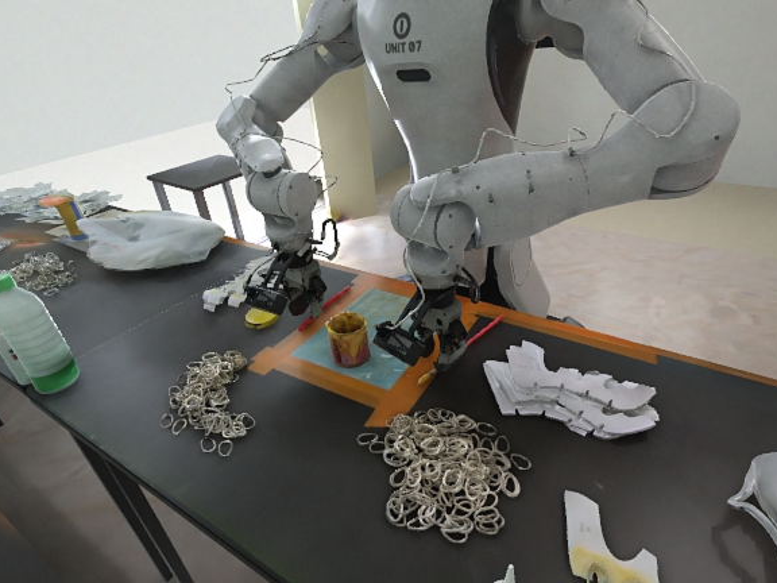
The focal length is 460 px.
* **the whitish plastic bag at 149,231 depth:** 1.206 meters
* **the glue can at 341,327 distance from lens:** 0.817 meters
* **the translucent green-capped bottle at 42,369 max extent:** 0.185 meters
